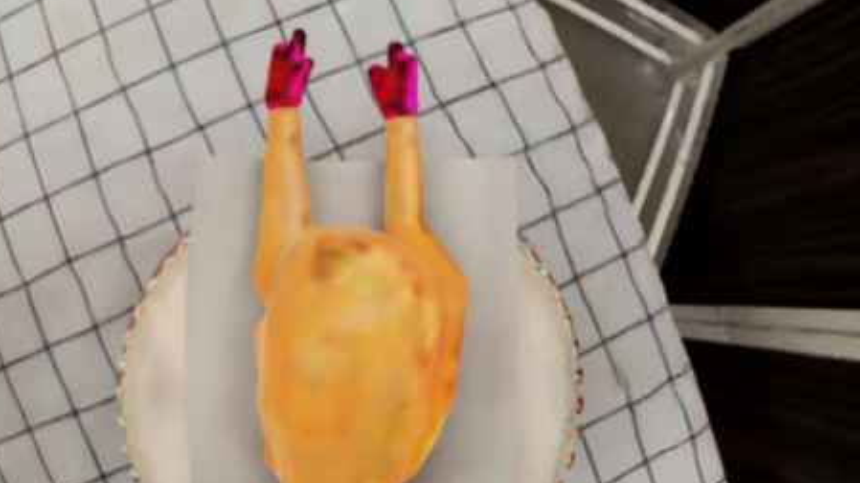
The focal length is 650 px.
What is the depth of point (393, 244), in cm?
22.0
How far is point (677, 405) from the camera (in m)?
0.41
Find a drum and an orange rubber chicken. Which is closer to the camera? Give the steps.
Drum: at (158, 378), depth: about 26.5 cm
Orange rubber chicken: at (374, 326), depth: about 20.2 cm
Depths: 20.2 < 26.5
Closer: orange rubber chicken
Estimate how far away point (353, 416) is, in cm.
20.5
